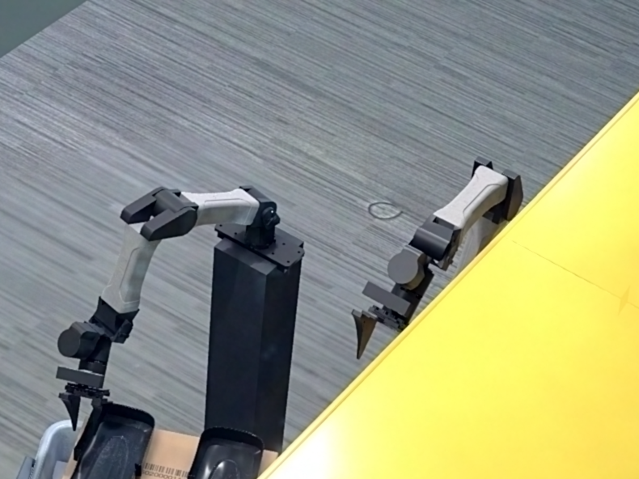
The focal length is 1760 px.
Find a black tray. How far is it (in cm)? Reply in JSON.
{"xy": [115, 455], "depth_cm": 367.9}
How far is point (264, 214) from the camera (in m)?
3.69
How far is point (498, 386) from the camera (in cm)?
269.7
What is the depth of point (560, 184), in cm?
303.8
